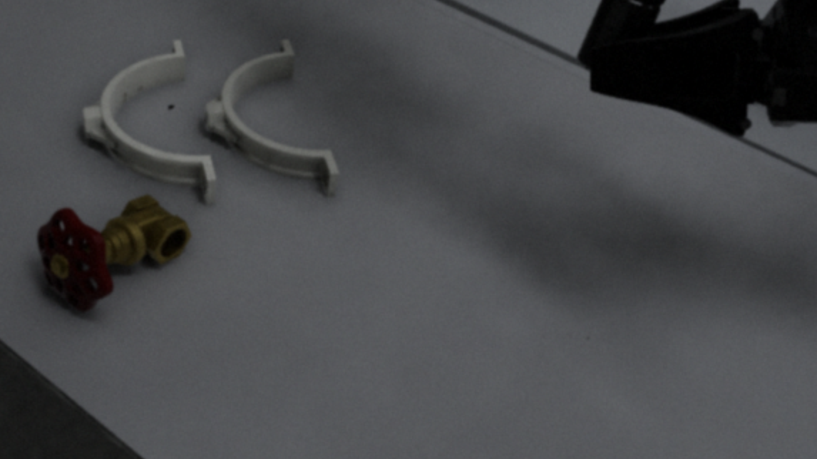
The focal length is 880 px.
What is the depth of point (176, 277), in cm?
47.0
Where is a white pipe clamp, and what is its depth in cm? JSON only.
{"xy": [254, 153], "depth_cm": 54.7}
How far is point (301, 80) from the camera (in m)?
0.63
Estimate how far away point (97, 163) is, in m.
0.53
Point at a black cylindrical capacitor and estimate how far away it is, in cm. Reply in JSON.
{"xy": [635, 6], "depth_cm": 41.3}
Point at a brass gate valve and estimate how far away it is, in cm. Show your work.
Pixel: (148, 224)
Edges: (45, 277), (162, 206)
Size in pixels = √((162 - 45)² + (277 - 206)²) = 137 px
Physical size ≈ 6.8 cm
Distance = focal length × physical size / size in pixels = 880 × 6.8 / 137 = 43.7 cm
